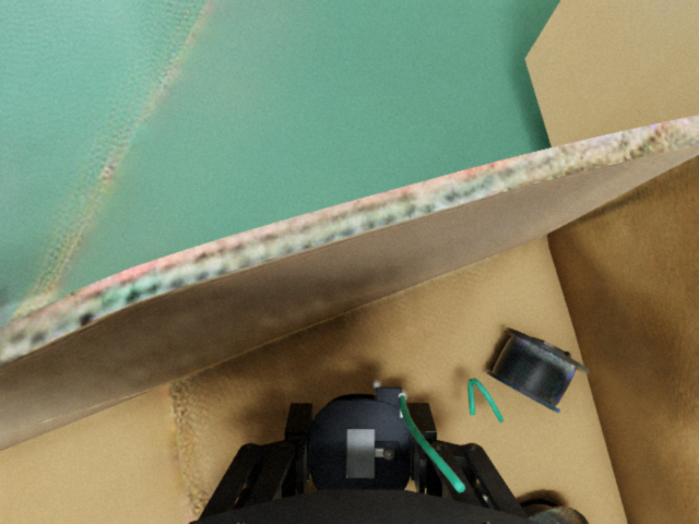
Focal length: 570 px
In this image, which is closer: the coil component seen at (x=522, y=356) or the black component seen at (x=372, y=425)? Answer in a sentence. Comparing the coil component seen at (x=522, y=356) with the black component seen at (x=372, y=425), the nearer to the camera is the black component.
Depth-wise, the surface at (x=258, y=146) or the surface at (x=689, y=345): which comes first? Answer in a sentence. The surface at (x=258, y=146) and the surface at (x=689, y=345) differ in depth, and the closer of them is the surface at (x=689, y=345).
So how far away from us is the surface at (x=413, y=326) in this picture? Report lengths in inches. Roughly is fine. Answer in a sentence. Along the camera's viewing axis, the surface at (x=413, y=326) is 10 in out.
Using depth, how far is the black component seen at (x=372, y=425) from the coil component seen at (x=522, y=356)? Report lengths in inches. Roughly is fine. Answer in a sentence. Going straight from the black component seen at (x=372, y=425) to the coil component seen at (x=522, y=356) covers 3 in.
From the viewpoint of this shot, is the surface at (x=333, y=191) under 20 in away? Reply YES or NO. YES
